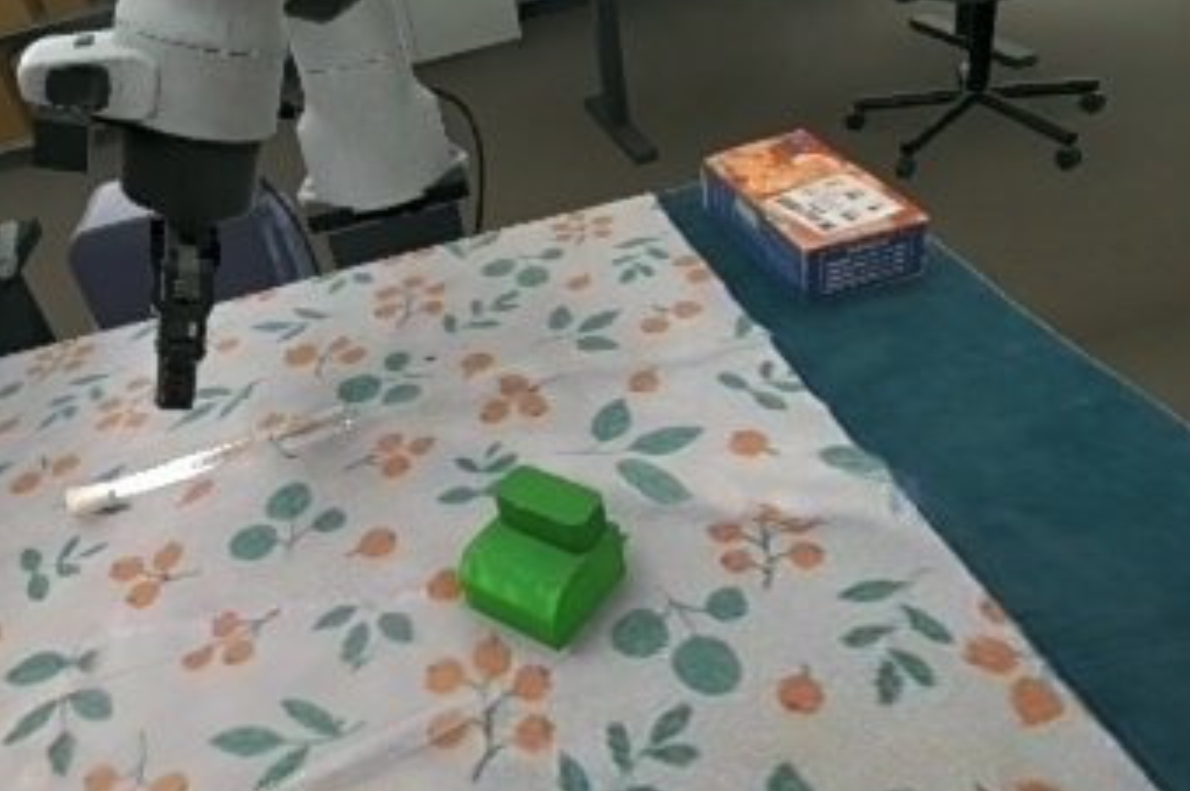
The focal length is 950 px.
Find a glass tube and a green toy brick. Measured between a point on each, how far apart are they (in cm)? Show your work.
Glass tube: pixel (281, 435), depth ≈ 66.3 cm
Green toy brick: pixel (540, 523), depth ≈ 49.2 cm
Offset in the image plane ≈ 17.7 cm
Depth offset = 66.3 − 49.2 = 17.1 cm
Total distance = √(offset in the image plane² + depth offset²) = √(17.7² + 17.1²) = 24.6 cm
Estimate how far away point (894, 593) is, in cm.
47.9
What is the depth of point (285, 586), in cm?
56.3
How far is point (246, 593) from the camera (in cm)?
56.4
